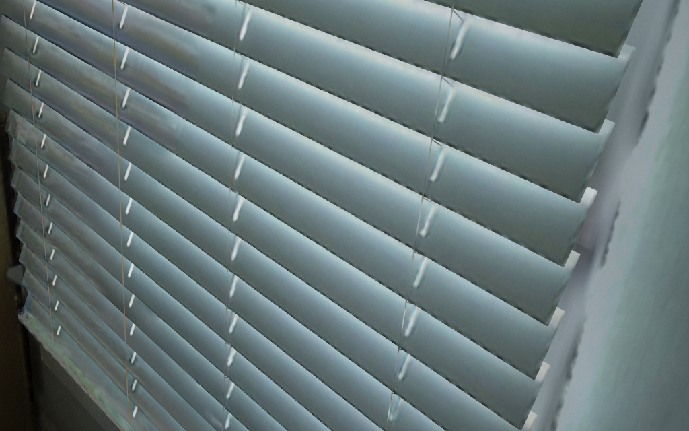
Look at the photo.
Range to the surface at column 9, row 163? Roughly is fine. 53 in
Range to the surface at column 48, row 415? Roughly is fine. 60 in
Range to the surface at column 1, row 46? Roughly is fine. 50 in
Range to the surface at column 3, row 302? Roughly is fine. 56 in
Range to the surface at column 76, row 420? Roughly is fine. 56 in
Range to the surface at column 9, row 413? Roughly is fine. 60 in
